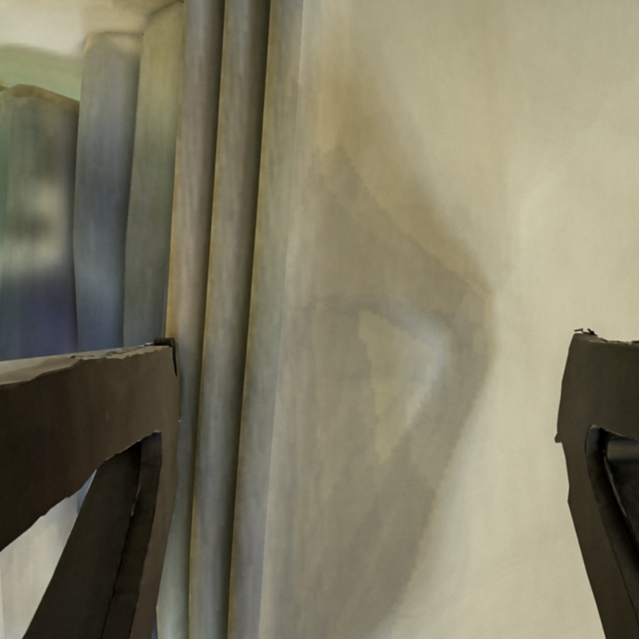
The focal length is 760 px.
Relative to the camera, the spot at (x=545, y=236) sits at a depth of 5 inches.
Looking through the camera, the spot at (x=315, y=61) is about 4 inches away.
From where the picture was taken, the spot at (x=567, y=506) is about 5 inches away.
The range from the camera to the spot at (x=439, y=281) is 4 inches.
The depth gap between the spot at (x=459, y=241) and the farther spot at (x=40, y=60) is 2 inches.
The camera depth at the spot at (x=505, y=484) is 5 inches.
